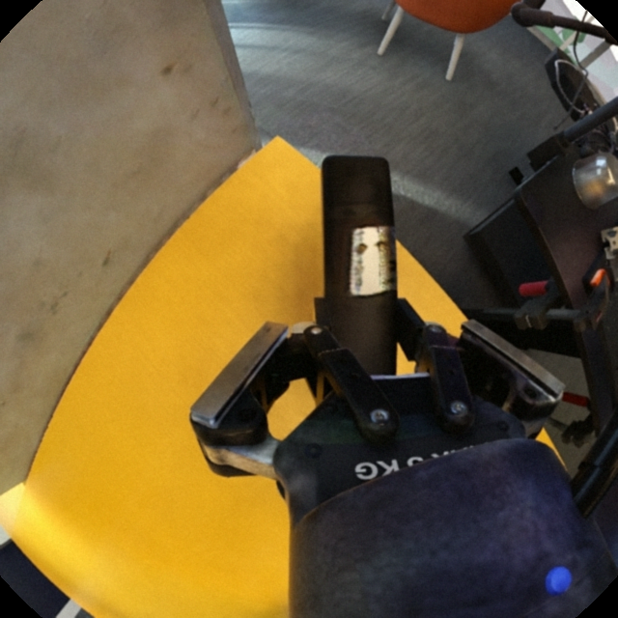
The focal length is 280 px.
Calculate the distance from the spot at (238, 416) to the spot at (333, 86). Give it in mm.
1394 millimeters
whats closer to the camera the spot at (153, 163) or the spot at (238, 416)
the spot at (238, 416)
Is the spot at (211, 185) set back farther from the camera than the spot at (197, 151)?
yes
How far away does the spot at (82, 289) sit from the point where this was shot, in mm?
204 millimeters
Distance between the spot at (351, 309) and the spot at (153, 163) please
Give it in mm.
184 millimeters
